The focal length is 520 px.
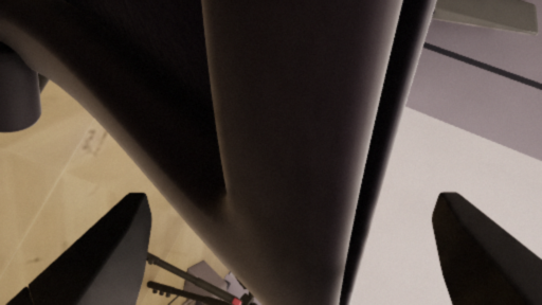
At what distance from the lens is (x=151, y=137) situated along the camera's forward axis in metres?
0.16

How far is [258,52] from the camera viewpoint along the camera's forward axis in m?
0.07

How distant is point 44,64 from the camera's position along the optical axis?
0.23m

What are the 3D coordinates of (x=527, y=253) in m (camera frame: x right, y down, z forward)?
(0.049, 0.019, 0.099)

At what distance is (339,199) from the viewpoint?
8.5cm

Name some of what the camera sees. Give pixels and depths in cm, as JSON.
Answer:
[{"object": "tripod", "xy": [229, 299], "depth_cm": 168.8}]

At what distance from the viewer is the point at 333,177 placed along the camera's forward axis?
0.08 meters

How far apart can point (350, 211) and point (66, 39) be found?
15.7cm

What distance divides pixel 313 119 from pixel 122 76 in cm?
12.6

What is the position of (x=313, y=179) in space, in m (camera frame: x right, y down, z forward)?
(0.007, 0.004, 0.085)

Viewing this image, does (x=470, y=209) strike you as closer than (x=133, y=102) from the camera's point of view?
Yes

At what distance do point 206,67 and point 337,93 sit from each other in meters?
0.09

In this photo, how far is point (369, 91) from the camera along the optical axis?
6.8 cm

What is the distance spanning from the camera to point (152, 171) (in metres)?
0.17

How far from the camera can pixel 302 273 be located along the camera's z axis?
0.11 m

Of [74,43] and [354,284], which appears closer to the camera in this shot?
[354,284]

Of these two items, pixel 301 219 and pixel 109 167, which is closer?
pixel 301 219

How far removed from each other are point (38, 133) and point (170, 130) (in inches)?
43.22
